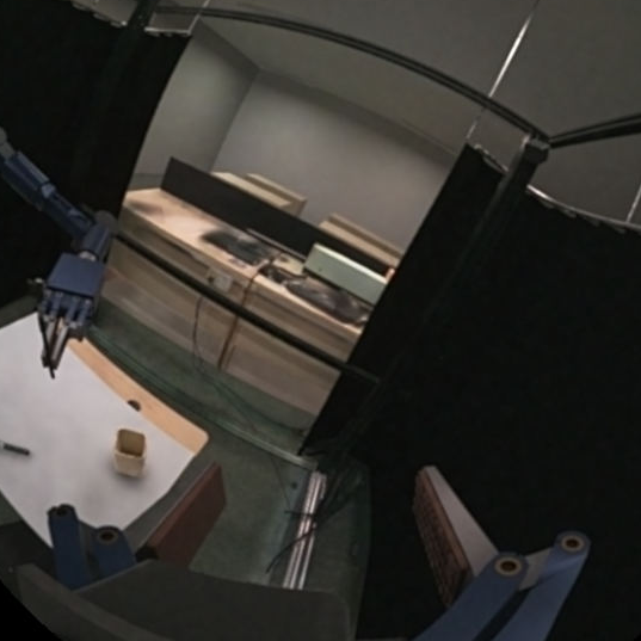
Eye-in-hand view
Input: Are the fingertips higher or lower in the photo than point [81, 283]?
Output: In the photo, the fingertips appear lower than point [81, 283].
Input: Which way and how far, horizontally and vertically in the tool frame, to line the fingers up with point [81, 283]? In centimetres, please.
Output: Go 37 cm to the left and 10 cm up.
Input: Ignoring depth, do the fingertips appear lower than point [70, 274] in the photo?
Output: Yes.
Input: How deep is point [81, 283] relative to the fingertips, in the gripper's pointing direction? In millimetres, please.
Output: 217 mm from the fingertips.
